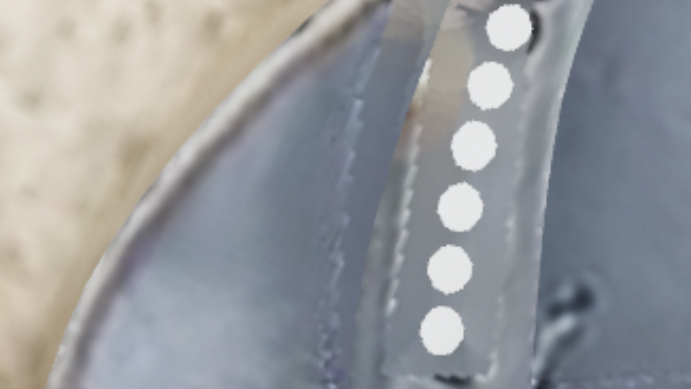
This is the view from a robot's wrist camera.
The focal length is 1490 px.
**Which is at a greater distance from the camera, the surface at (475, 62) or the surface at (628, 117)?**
the surface at (628, 117)

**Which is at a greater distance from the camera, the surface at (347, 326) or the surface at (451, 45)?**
the surface at (347, 326)

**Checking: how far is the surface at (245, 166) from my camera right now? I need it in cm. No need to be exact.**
19 cm

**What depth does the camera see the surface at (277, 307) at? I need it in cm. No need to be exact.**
19 cm

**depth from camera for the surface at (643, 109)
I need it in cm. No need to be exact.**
19 cm

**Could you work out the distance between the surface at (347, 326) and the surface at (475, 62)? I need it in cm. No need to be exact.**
5 cm

